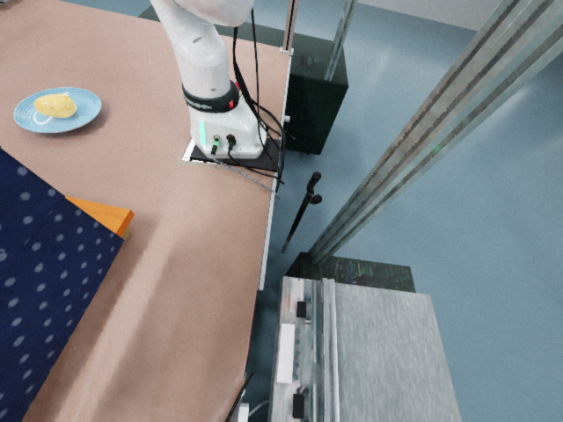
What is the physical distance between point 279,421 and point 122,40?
1.36 m

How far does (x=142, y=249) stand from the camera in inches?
18.29

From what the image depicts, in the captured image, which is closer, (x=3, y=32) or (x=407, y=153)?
(x=407, y=153)

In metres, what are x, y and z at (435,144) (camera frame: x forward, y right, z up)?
(0.309, 0.226, 0.098)

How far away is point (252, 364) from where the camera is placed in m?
1.00

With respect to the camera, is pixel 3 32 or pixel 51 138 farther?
pixel 3 32

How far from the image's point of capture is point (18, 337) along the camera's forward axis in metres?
0.23

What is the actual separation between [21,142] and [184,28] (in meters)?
0.55

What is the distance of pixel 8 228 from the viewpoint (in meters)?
0.20

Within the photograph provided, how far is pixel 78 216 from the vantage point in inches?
10.78

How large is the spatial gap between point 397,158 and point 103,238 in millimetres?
506

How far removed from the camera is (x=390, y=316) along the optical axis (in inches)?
21.33

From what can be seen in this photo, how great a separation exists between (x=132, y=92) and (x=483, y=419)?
2.09 metres

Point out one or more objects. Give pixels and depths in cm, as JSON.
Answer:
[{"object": "yellow potato", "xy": [63, 103], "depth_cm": 57.6}, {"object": "blue plate", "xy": [28, 119], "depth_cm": 57.6}]

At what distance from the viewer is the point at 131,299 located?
41.5 cm

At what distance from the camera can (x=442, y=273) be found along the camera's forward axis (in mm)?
1388

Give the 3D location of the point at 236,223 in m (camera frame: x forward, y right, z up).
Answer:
(0.527, -0.114, -0.032)

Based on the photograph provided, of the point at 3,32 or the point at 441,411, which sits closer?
the point at 441,411
